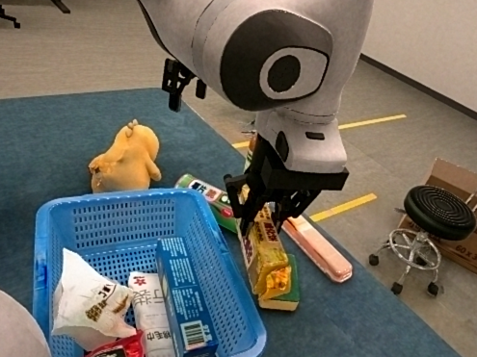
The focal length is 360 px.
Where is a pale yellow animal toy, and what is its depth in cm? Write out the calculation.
Pixel: (135, 171)
Opposite edges: (95, 158), (156, 153)
Apparent span = sqrt((156 - 95)**2 + (158 - 153)**2) = 61 px
Physical span ~ 12.8 cm
Depth = focal length * physical span / apparent span = 360 * 12.8 / 61 = 75.5 cm
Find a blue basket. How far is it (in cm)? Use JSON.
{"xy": [192, 201], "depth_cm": 68.0}
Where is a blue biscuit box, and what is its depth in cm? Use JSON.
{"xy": [169, 261], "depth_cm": 58.2}
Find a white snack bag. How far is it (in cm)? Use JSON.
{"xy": [89, 316], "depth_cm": 45.5}
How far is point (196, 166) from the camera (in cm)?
92.6
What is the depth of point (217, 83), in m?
0.298
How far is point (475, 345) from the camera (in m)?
1.610
